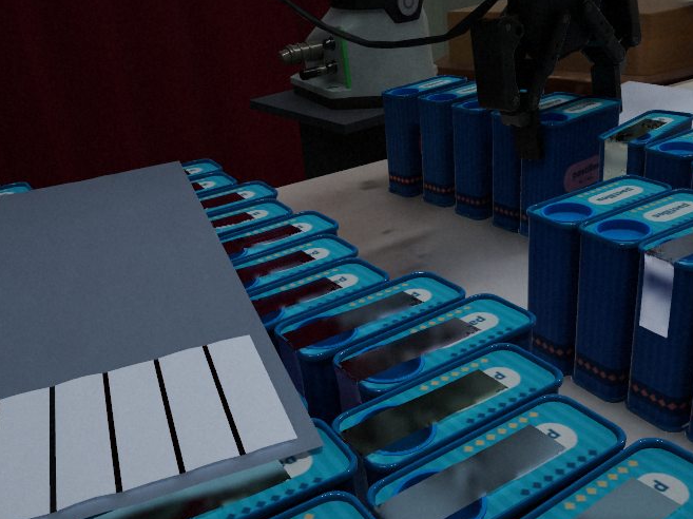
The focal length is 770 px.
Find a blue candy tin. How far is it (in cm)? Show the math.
Location: (609, 382)
Edge pixels: (574, 363), (669, 190)
Span in pixels = sqrt((669 - 574)^2 + (363 - 190)^2) = 197 px
True span ≈ 10.6 cm
Distance = focal length * true span / span in pixels = 770 * 10.6 / 197 = 41.4 cm
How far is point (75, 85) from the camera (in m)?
2.160
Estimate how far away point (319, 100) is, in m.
1.043
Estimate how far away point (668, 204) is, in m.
0.403
